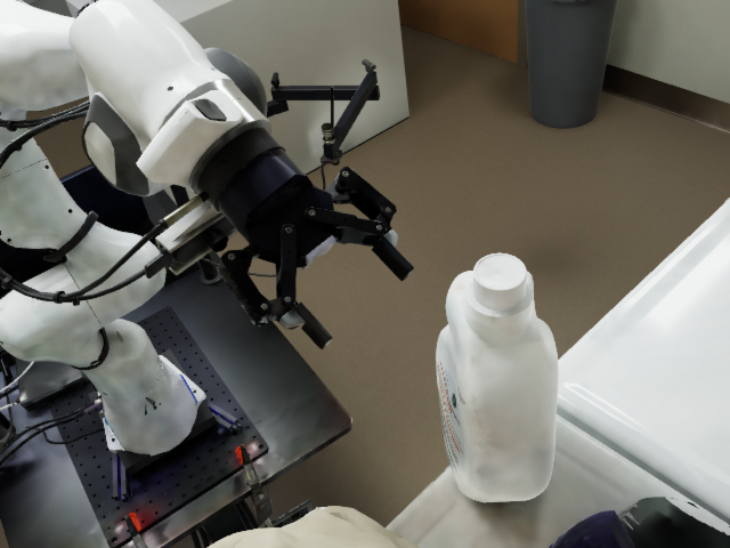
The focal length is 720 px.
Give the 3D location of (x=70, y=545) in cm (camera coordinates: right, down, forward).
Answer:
(-49.2, 45.2, 120.5)

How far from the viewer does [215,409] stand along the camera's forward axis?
1.314 meters

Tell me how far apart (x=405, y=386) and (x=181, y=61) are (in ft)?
5.999

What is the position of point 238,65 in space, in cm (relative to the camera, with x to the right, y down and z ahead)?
(-12.1, -20.0, 69.3)

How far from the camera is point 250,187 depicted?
559 mm

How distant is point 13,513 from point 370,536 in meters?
0.910

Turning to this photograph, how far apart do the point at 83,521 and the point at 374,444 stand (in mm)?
1065

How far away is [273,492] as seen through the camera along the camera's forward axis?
2.094m

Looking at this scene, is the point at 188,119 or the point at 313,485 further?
the point at 313,485

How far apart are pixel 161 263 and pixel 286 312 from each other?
0.472 ft

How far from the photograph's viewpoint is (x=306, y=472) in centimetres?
212.9

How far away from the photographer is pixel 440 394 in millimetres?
754

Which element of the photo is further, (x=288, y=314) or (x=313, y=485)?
(x=313, y=485)

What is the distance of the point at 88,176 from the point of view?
53.44 inches

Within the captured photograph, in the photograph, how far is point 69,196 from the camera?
103.3cm

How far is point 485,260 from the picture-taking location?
1.958 ft

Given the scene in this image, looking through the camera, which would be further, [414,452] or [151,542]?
[414,452]

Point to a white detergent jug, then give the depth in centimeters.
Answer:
[478, 417], 62.3 centimeters
